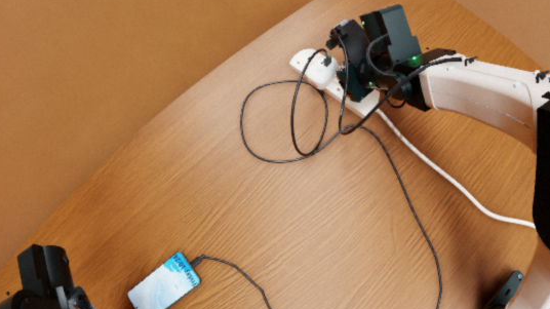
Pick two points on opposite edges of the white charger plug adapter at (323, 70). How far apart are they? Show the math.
Actual size ≈ 6.9 cm
Edge pixels: (310, 84), (335, 59)
Size in the image = sqrt((335 - 310)^2 + (84 - 59)^2) = 35 px
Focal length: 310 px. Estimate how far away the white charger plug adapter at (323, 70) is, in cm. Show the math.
Distance from the camera = focal length * actual size / size in the image = 310 * 6.9 / 35 = 61.1 cm
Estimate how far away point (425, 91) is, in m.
0.33
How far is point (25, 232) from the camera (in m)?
0.58
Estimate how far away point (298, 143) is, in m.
0.60
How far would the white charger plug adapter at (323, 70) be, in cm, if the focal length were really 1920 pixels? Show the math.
Distance from the camera = focal length * actual size / size in the image = 1920 * 6.9 / 35 = 378.5 cm
